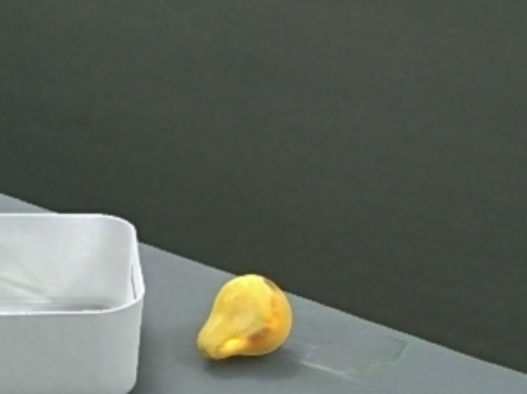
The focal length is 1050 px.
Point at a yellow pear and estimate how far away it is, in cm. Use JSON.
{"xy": [263, 315], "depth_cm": 94.0}
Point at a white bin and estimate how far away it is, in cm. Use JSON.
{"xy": [44, 293], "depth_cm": 102.5}
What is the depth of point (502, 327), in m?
1.77
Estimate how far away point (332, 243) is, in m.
1.87
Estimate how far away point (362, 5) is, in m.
1.67
